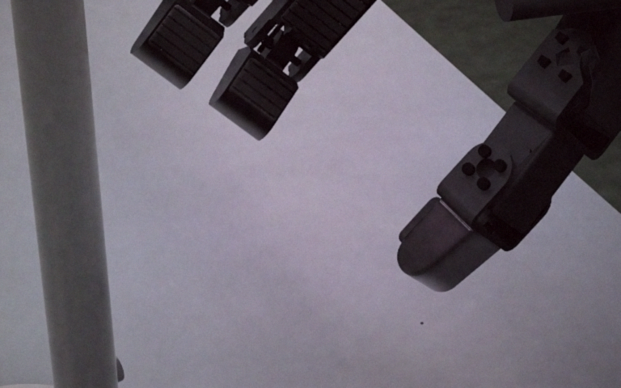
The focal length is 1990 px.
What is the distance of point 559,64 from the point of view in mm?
589

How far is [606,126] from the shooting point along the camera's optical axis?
1.970 feet

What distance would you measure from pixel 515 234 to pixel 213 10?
0.555 feet

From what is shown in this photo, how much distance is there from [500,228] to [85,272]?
132mm

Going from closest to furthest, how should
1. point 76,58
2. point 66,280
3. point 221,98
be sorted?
point 76,58, point 66,280, point 221,98

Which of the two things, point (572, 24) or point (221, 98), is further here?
point (221, 98)

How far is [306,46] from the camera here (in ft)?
2.37

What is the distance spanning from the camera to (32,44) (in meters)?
0.57

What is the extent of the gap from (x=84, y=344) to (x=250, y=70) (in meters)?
0.13

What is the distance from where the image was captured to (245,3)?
0.72 metres

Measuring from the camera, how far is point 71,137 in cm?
59.6

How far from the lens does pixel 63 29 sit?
0.57 m

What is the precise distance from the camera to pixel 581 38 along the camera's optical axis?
58.6 cm

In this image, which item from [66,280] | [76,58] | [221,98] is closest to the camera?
[76,58]

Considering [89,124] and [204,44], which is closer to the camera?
[89,124]

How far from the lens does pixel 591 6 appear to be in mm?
364

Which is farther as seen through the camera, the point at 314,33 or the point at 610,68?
the point at 314,33

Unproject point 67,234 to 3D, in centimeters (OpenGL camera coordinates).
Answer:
(-7.5, -1.2, -61.7)

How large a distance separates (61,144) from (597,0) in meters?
0.27

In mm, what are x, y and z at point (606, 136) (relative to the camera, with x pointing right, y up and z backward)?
(91, 18, -612)

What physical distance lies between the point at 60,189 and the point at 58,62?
0.05 meters

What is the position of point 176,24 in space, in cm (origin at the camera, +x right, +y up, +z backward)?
(-4.8, 6.1, -71.6)

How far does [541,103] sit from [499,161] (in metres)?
0.02
